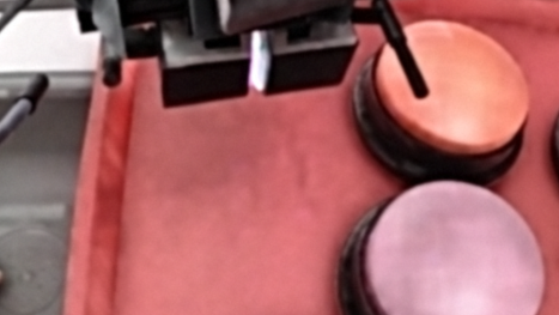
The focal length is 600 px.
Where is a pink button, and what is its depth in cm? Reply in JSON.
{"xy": [466, 256], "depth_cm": 21.5}
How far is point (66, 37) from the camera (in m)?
0.300
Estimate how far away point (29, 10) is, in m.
0.318
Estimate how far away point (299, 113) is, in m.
0.285
